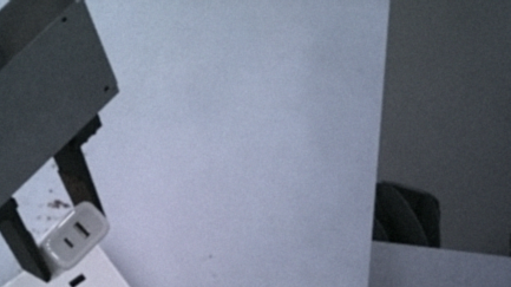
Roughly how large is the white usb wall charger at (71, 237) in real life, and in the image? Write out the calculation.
True size ≈ 4.9 cm
Opposite edges: (46, 263), (99, 210)
Size in the image = sqrt((99 - 46)^2 + (263 - 210)^2) = 75 px
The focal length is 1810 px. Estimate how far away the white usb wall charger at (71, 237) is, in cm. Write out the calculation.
Distance from the camera = focal length * true size / size in the image = 1810 * 4.9 / 75 = 118.3 cm
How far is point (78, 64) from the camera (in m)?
1.14
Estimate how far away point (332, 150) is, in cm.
138.8
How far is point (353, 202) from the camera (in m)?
1.38
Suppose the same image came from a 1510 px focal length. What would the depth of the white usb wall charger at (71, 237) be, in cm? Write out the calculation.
Distance from the camera = focal length * true size / size in the image = 1510 * 4.9 / 75 = 98.7 cm
